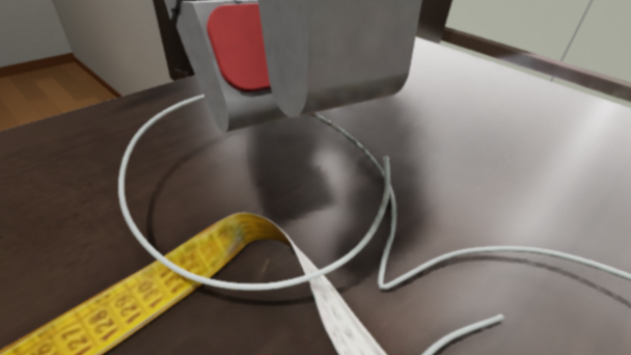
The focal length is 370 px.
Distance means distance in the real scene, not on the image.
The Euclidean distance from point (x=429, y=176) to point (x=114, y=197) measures 18.6 cm.
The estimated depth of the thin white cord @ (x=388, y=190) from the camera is 16.0 cm.
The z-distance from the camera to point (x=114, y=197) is 20.3 cm.
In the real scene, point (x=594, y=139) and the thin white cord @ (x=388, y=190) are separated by 21.7 cm, point to point.
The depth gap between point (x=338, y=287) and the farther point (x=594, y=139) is 11.9 cm.
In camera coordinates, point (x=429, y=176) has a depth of 23.4 cm.
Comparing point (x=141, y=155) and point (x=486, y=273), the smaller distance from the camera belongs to point (x=486, y=273).
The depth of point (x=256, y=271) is 16.8 cm.
